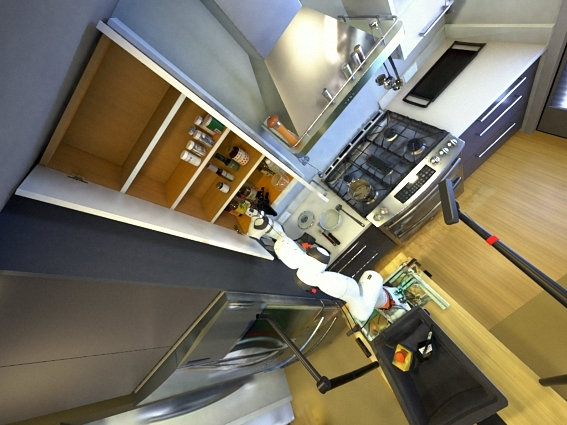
Q1. The cupboard door at (106, 206) — depth (cm)?
A1. 80.1 cm.

Q2. In this picture, how far from the camera is the counter drawer at (377, 240) (cm)?
A2. The counter drawer at (377, 240) sits about 192.4 cm away.

Q3. Tell me the depth offset from pixel (386, 51) to the black griddle tray at (450, 62). Use cm.
A3. Something like 58.1 cm.

Q4. How far does pixel (109, 394) lie from the point of view of this shot (cm)?
A4. I'd say 114.5 cm.

Q5. Could you check if pixel (82, 335) is closer to the camera than 200 cm? Reply YES or NO.
A5. YES.

